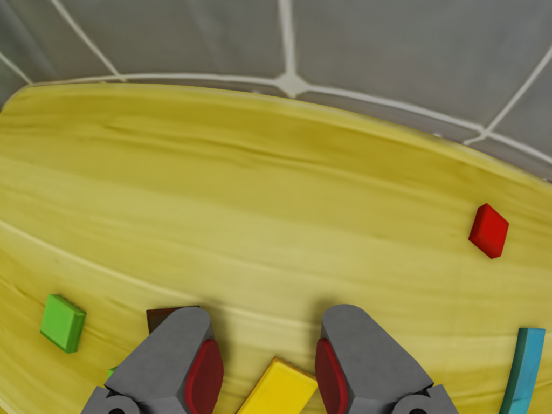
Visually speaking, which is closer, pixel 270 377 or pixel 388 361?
pixel 388 361

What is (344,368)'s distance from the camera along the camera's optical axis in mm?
77

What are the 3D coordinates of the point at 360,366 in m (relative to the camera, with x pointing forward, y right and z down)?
(0.077, 0.028, 0.053)

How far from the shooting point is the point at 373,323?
0.10m

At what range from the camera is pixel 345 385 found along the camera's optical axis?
2.88 inches

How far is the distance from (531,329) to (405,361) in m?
0.17

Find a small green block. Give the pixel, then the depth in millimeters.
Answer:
(59, 324), 125 millimeters

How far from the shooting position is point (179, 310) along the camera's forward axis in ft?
0.35

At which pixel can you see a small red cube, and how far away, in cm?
(487, 235), 15.2 cm

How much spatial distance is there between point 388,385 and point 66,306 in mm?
180

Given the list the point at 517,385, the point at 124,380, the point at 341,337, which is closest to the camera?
the point at 124,380

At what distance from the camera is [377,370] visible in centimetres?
7.4

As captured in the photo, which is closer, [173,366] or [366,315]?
[173,366]

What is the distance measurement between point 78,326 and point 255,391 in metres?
0.12

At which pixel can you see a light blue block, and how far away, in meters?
[523,386], 0.113 meters

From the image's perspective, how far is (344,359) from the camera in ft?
0.26

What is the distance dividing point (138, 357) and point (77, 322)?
3.64 inches

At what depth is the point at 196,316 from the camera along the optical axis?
0.337 ft

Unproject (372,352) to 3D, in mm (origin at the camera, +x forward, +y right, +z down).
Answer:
(82, 34, 51)

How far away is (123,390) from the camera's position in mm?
66
